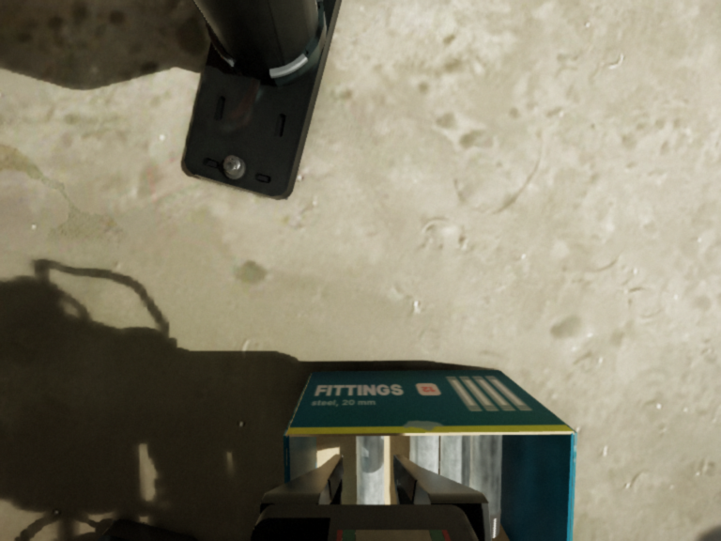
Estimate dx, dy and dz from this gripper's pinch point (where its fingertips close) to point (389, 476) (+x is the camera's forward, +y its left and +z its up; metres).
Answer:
(0.025, -0.016, -0.029)

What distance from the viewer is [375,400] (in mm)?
134

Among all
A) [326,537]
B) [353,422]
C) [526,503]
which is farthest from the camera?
[526,503]

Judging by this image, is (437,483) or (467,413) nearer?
(437,483)

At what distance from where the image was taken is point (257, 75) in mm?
145

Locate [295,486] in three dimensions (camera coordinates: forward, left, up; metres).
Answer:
(0.091, 0.026, -0.085)

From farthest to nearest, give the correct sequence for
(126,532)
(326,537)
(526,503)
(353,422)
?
1. (126,532)
2. (526,503)
3. (353,422)
4. (326,537)

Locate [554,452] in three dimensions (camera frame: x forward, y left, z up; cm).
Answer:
(11.9, -9.9, -9.3)

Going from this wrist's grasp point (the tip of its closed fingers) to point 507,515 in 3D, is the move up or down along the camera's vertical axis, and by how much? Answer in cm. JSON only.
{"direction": "down", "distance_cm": 3.9}

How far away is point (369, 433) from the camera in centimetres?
10.9

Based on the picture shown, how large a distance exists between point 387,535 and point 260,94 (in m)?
0.219

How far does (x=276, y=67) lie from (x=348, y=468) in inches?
10.74

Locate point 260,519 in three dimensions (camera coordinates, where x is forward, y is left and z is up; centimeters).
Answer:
(7.5, 3.2, -8.1)

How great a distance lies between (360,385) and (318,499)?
2.74 inches

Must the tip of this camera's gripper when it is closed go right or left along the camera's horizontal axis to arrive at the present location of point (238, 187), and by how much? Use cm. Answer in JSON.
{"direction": "left", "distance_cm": 8.5}

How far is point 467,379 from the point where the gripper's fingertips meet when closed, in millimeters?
84

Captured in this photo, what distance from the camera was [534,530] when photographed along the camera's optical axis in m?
0.132

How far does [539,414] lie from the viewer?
121 mm

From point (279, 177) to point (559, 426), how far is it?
20.6cm

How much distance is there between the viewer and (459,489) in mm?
87

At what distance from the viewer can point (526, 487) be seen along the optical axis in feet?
0.454

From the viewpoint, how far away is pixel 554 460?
4.67 inches

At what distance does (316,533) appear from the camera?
7.4 cm

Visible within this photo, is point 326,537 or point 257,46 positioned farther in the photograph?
point 257,46

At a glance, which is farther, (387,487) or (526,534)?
(387,487)

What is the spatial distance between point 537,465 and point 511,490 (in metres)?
0.041
